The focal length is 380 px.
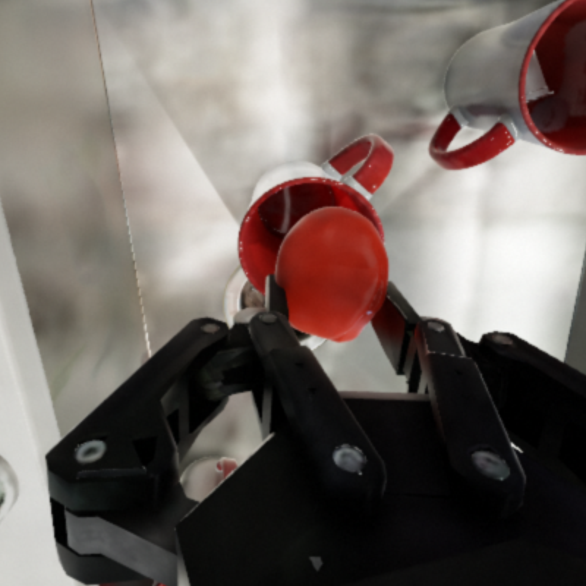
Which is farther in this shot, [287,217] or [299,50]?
[287,217]

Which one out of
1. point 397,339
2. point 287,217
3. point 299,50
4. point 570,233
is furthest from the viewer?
point 570,233

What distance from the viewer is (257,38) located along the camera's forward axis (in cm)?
26.1

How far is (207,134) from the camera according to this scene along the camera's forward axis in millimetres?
294

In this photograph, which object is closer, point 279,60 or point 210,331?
point 210,331

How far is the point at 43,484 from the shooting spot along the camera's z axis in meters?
0.214

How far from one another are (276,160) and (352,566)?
0.956 feet

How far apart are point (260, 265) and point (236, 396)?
203mm

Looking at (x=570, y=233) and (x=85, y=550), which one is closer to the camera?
(x=85, y=550)

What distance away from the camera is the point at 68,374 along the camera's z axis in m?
0.233

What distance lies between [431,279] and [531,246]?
93 mm

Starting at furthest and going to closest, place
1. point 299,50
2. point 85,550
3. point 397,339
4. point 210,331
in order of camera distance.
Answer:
point 299,50 > point 397,339 > point 210,331 > point 85,550

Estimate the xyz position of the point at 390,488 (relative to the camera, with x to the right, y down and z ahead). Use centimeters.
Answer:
(1.7, 3.4, 7.8)

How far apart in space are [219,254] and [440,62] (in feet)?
0.813

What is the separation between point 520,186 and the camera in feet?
1.097

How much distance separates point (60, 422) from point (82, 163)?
163 mm

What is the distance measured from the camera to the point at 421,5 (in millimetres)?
260

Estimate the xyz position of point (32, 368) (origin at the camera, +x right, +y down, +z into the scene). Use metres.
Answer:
(-0.136, 0.037, 0.198)

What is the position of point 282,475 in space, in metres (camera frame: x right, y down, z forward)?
(-0.003, 0.033, 0.079)

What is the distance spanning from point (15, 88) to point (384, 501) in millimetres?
232

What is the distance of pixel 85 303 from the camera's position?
0.822 feet

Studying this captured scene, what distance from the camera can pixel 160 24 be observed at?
0.820ft

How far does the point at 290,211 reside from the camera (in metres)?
0.328
